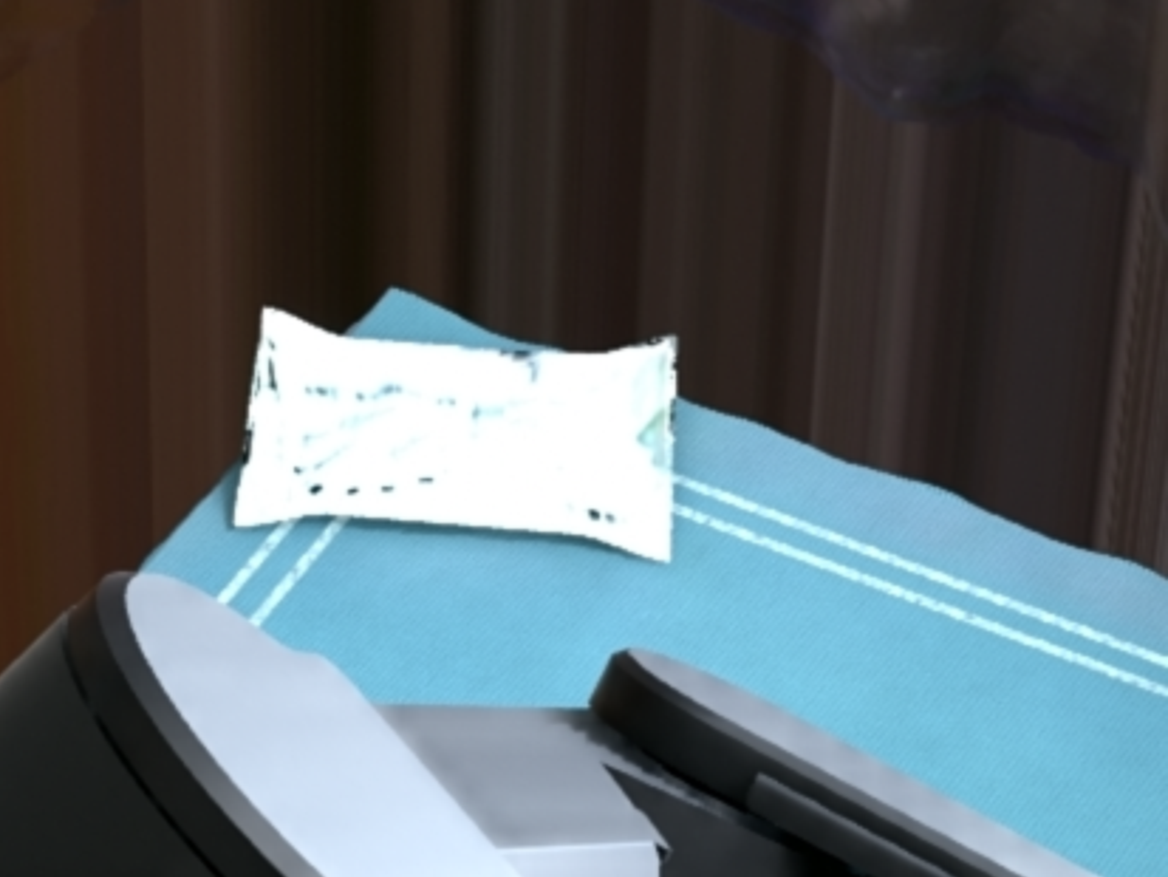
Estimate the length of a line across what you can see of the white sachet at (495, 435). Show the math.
Real size ~ 14.8 cm
Endpoints: (248, 419), (672, 448)
Apparent size = sqrt((672 - 248)**2 + (448 - 419)**2) = 425 px
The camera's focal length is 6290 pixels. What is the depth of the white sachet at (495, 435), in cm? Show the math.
Distance = focal length * real size / apparent size = 6290 * 14.8 / 425 = 219.0 cm
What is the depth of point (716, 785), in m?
1.525
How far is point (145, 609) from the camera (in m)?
1.211
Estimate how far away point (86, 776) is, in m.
1.177
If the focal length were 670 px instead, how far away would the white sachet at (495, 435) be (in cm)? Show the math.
Distance = focal length * real size / apparent size = 670 * 14.8 / 425 = 23.3 cm
